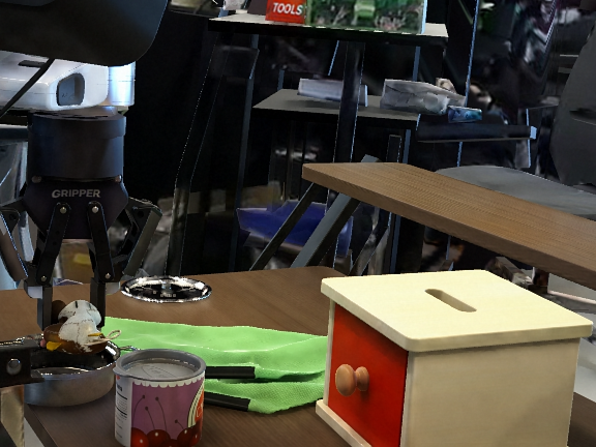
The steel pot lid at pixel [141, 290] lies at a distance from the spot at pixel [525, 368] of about 51.5cm.
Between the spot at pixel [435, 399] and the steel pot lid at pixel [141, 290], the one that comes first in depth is the spot at pixel [435, 399].
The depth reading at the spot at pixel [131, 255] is 85.5cm.
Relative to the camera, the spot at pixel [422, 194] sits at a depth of 112.0cm.
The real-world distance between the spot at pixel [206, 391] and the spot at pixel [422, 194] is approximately 37.1cm.
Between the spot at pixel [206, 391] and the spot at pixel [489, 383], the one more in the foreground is the spot at pixel [489, 383].
